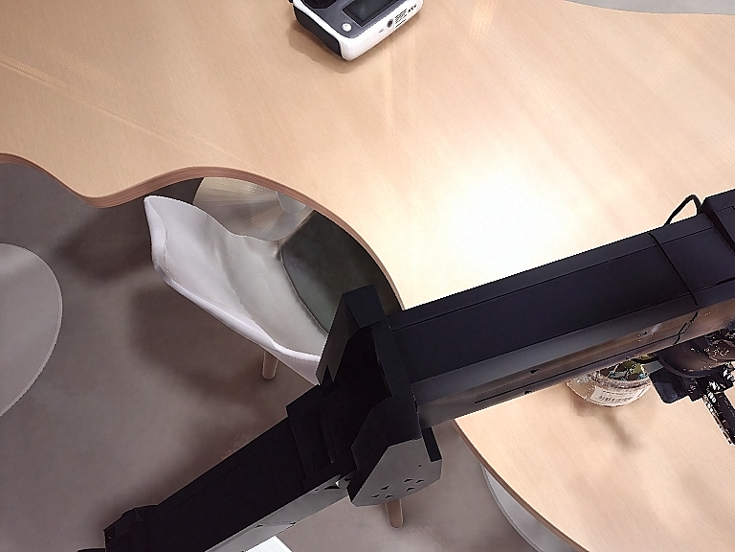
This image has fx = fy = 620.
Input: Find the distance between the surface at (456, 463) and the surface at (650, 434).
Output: ~0.80 m
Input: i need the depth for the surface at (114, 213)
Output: ~1.83 m
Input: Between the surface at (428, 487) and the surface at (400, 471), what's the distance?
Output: ~1.09 m
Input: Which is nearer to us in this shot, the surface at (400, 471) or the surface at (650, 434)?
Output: The surface at (400, 471)
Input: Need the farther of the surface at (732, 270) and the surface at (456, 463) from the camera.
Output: The surface at (456, 463)
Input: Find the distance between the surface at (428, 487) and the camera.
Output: ~1.35 m
